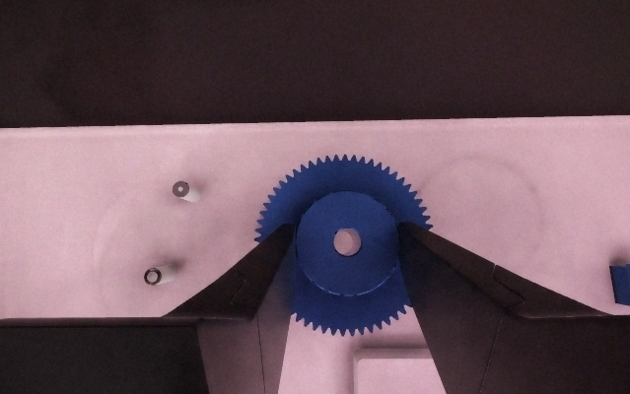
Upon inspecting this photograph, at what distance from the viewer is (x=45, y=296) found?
15.9 centimetres

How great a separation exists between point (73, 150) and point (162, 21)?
8.6 cm

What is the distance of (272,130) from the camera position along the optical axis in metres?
0.17

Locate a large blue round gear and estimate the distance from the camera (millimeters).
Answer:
(324, 200), 107 millimeters

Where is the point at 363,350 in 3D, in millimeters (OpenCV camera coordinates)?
(22, 72, 157)

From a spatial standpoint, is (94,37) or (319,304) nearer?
(319,304)

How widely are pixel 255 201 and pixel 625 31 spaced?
8.62 inches

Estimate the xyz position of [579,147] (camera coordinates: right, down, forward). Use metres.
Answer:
(0.132, -0.025, 0.175)

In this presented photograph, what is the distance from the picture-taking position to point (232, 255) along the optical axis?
0.538 ft

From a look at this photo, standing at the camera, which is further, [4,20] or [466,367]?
[4,20]

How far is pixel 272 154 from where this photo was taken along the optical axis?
17.1 centimetres

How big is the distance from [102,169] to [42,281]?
62mm

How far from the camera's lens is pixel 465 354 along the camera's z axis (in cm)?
7.1

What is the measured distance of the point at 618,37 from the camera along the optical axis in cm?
19.0

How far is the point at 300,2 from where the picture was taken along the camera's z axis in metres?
0.19

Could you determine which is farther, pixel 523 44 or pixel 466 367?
pixel 523 44

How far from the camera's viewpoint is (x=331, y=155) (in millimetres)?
172

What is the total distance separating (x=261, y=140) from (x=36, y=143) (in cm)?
11.9
